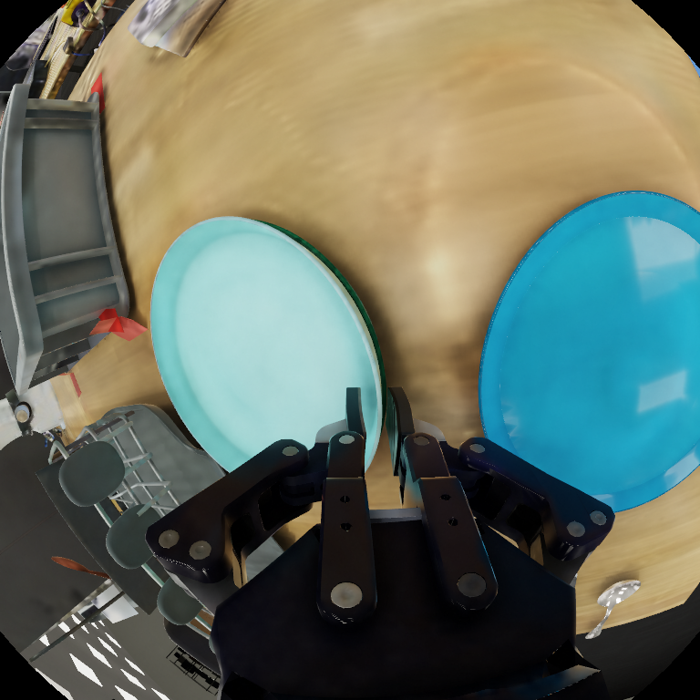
[request] Estimate depth: the flat rectangular packet seen at (183,42).
[reply] 13.3 cm.
[request] Estimate depth: the point at (416,546).
[reply] 6.3 cm.
[request] Estimate depth: the point at (334,375).
[reply] 16.4 cm.
[request] Estimate depth: the point at (276,633).
[reply] 4.1 cm.
[request] Estimate depth: the point at (82,242).
[reply] 20.0 cm.
[request] Estimate depth: the point at (602,427).
[reply] 12.1 cm.
